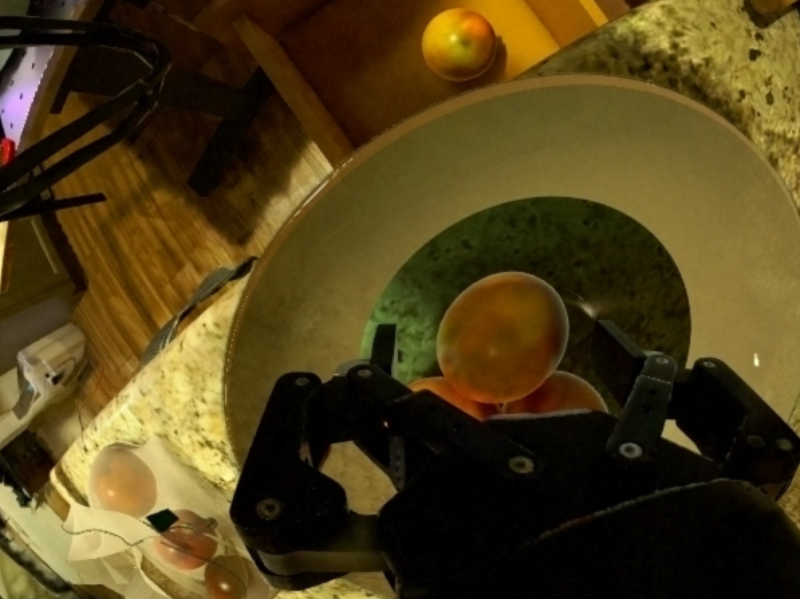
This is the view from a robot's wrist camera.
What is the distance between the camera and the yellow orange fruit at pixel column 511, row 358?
It's roughly 14.4 cm from the lens.
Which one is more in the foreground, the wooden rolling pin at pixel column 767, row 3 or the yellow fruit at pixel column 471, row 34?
The wooden rolling pin, it seems.
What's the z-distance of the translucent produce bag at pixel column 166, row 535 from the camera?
It's 18.1 cm away.
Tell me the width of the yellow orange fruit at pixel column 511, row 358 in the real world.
6.1 cm or so.
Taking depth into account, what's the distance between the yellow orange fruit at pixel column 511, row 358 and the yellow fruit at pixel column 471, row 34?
The distance is about 25.9 cm.
